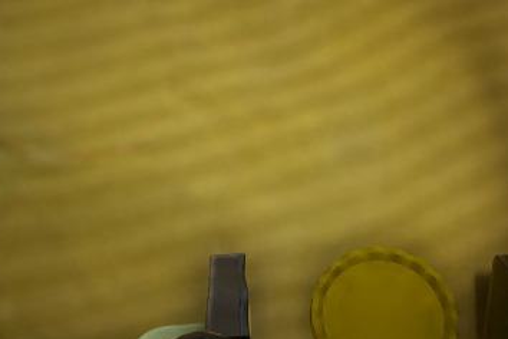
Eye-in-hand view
which one closer to gripper, the spot at pixel column 42, row 164 or the spot at pixel column 29, row 20?
It would be the spot at pixel column 42, row 164.

To center the gripper on the spot at pixel column 485, row 247, go left or right?
Easy: right.

By how much should the gripper move forward to bring its tips level with the spot at pixel column 485, row 247?
Around 0.5 inches forward.

How far above or below the gripper's pointing line is the spot at pixel column 485, row 247 in the wrist camera image?
Looks like 0.2 inches up.

